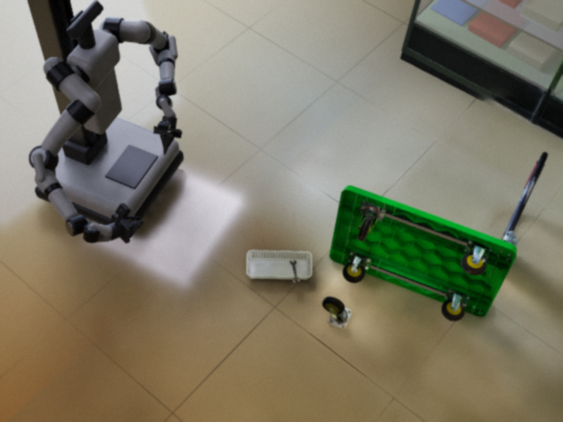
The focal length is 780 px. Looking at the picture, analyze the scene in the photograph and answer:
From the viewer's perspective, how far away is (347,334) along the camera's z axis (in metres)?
3.163

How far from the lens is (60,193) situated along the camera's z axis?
9.030 feet

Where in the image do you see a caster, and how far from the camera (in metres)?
(371,210), 2.991 metres

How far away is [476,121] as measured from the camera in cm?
386.1

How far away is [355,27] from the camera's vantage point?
422.5 cm

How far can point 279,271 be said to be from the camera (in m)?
3.321

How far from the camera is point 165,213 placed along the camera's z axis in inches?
136.79

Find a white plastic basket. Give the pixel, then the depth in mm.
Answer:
(278, 265), 3339 mm

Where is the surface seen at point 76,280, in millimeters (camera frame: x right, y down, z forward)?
(-861, 289, 3262)

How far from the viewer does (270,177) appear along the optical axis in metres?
3.613

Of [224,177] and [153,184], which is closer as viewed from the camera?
[153,184]

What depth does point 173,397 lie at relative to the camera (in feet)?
9.782

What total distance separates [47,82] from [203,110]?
2.659 ft

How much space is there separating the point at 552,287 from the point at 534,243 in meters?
0.221

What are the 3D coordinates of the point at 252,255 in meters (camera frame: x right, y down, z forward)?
(-0.126, 0.190, 3.333)

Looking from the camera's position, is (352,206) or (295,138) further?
(295,138)

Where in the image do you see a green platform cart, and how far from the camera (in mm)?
(391, 248), 3183 mm

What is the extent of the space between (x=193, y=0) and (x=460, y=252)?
2206mm

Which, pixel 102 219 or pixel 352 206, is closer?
pixel 352 206

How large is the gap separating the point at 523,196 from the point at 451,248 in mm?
364
